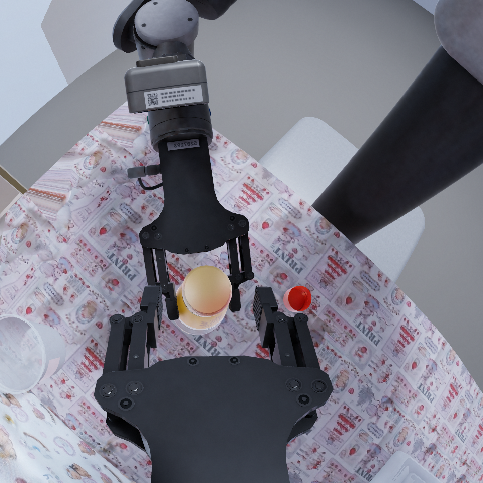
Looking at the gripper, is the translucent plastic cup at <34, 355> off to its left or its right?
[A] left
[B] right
A

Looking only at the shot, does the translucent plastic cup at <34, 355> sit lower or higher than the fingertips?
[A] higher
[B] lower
B

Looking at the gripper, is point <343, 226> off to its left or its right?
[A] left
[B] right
B

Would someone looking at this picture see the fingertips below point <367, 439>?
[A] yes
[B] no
B

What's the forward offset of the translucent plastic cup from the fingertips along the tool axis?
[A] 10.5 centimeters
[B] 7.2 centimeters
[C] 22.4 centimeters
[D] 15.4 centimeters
D

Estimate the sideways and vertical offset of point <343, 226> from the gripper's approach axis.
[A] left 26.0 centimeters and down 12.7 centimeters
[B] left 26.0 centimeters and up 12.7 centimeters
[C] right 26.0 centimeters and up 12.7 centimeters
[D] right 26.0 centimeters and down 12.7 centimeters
D

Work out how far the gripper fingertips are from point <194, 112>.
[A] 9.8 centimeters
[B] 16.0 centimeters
B

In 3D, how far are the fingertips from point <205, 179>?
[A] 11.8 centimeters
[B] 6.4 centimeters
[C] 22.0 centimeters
A

